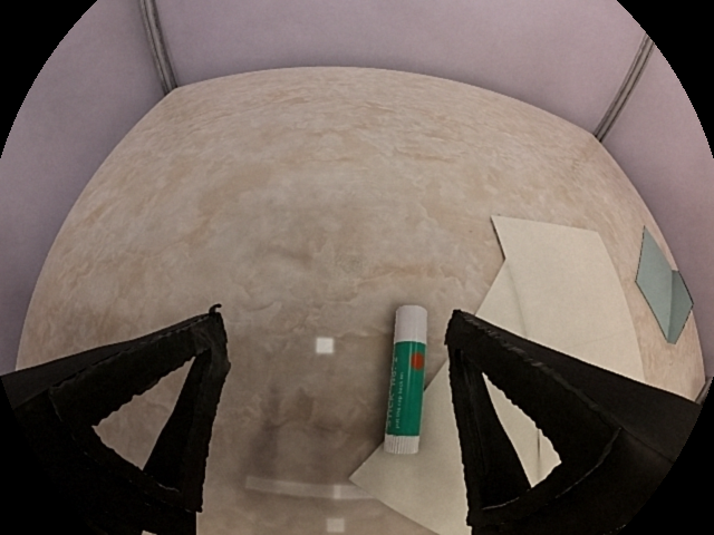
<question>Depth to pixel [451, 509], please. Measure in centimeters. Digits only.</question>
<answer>9.9</answer>
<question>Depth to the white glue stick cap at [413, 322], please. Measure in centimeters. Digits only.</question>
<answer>14.3</answer>
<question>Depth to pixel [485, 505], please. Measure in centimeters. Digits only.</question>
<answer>3.9</answer>
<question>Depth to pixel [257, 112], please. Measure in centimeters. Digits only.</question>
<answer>29.3</answer>
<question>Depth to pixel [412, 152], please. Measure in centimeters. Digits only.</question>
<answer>25.6</answer>
